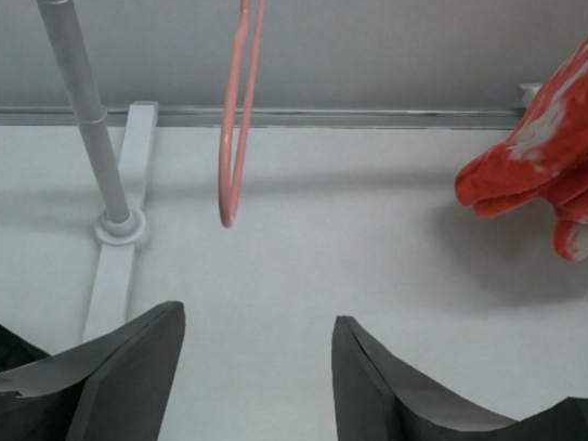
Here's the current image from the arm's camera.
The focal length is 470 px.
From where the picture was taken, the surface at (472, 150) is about 587 mm away.
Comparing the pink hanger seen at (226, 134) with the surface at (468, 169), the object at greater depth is the surface at (468, 169).
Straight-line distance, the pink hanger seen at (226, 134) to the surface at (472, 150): 514 mm.
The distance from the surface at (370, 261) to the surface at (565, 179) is 192 mm.
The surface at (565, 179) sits 338 mm from the camera.
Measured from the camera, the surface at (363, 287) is 461 mm away.
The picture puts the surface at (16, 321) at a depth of 414 mm.
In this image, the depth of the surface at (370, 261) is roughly 480 mm.
